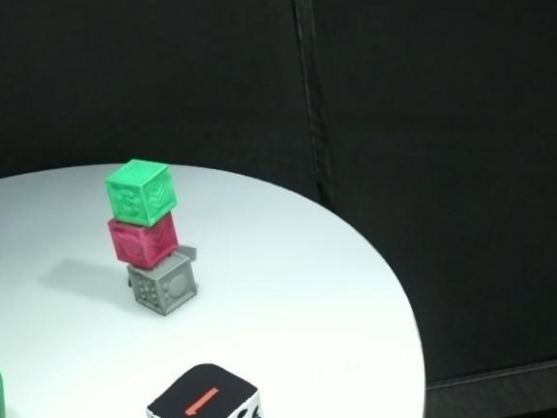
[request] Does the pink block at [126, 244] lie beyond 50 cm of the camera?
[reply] yes
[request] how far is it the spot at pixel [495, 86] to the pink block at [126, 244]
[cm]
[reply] roughly 82 cm
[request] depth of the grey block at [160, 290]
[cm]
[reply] roughly 98 cm
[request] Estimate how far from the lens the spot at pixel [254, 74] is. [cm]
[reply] roughly 144 cm
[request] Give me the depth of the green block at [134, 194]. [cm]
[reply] roughly 95 cm
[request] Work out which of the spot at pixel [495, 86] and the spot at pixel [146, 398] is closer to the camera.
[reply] the spot at pixel [146, 398]
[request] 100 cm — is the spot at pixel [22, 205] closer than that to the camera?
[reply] no
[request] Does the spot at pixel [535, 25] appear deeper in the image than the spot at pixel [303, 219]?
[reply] yes
